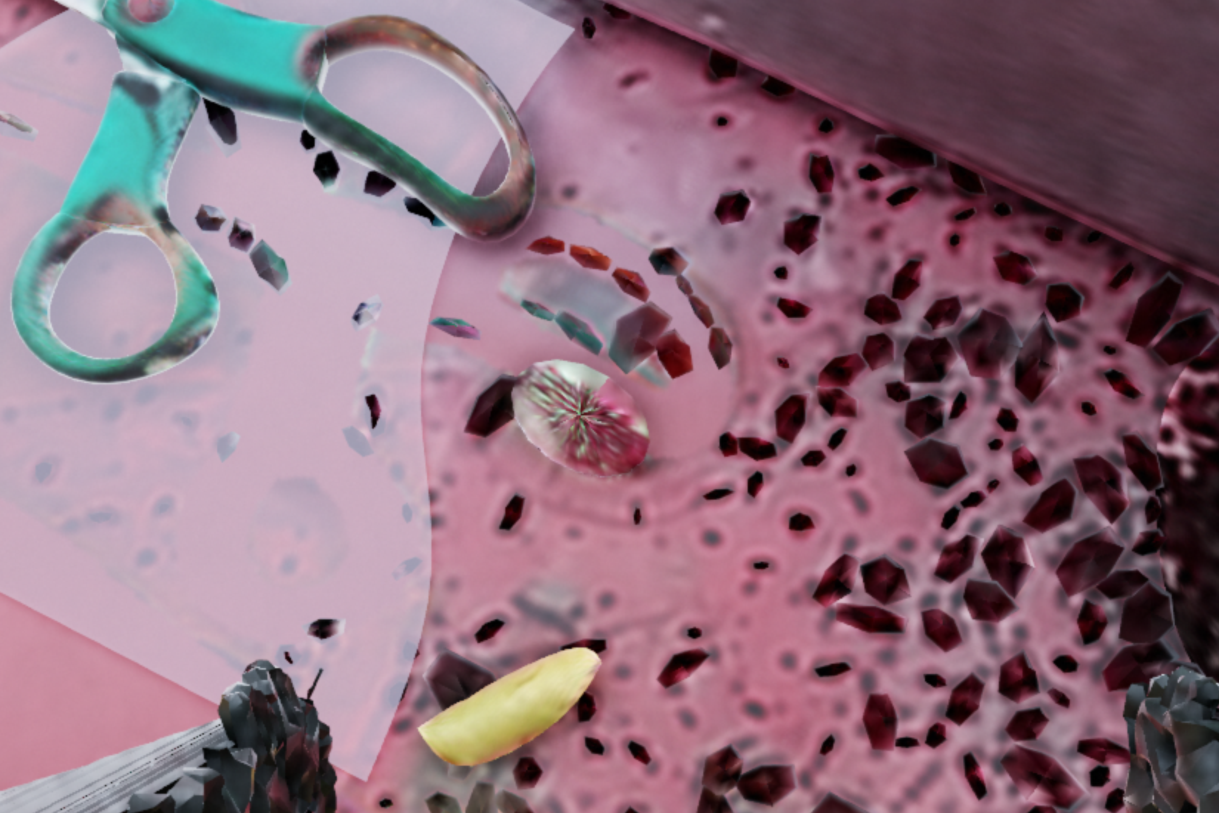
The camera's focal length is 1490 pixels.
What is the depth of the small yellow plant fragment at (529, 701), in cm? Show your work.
Actual span: about 2.9 cm
Endpoints: (437, 753), (601, 661)
Span in pixels = sqrt((601 - 437)^2 + (753 - 661)^2) = 188 px
Depth = focal length * actual span / span in pixels = 1490 * 2.9 / 188 = 23.0 cm
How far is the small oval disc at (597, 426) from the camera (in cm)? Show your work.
Actual span: about 2.5 cm
Endpoints: (514, 385), (646, 451)
Span in pixels = sqrt((646 - 514)^2 + (451 - 385)^2) = 148 px
Depth = focal length * actual span / span in pixels = 1490 * 2.5 / 148 = 25.2 cm
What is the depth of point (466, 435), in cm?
25.1
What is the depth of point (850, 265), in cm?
25.9
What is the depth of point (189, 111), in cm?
26.3
